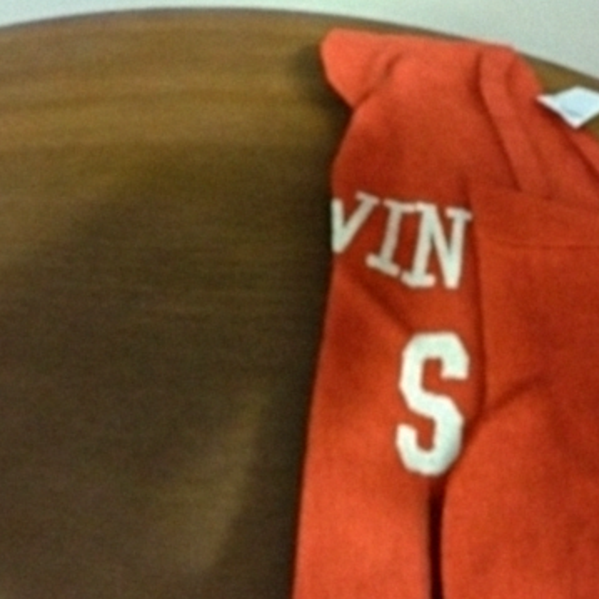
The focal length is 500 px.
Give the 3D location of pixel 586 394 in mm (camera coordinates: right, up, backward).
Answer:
(107, -31, -165)

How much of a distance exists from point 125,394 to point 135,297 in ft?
0.128

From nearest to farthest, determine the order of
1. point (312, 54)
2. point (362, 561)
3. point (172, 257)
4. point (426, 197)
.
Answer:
point (362, 561), point (172, 257), point (426, 197), point (312, 54)

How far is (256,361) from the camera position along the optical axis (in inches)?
6.93

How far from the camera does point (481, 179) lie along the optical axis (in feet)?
0.737

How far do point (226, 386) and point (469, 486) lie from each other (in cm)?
8.8

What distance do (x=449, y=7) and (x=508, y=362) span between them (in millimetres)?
261

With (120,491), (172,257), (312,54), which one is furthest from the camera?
(312,54)

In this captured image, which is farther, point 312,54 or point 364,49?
point 312,54

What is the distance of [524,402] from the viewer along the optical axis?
0.162 m

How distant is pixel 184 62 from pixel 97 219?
123 mm

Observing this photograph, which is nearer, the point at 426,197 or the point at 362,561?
the point at 362,561

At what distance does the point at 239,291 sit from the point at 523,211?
13.2 cm

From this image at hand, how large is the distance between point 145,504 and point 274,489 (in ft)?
0.139

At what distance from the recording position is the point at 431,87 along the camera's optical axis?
0.843ft

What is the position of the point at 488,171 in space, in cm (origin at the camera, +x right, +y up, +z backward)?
(9.2, 6.6, -23.4)

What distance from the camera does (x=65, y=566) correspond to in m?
0.133

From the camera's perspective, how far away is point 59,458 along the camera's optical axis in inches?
5.94

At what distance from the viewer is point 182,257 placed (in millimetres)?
196

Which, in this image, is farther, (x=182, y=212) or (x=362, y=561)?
(x=182, y=212)

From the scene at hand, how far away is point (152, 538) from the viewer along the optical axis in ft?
0.463

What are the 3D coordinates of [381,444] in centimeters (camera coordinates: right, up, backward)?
(2.5, -4.4, -14.9)

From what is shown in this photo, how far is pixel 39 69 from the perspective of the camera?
263 millimetres
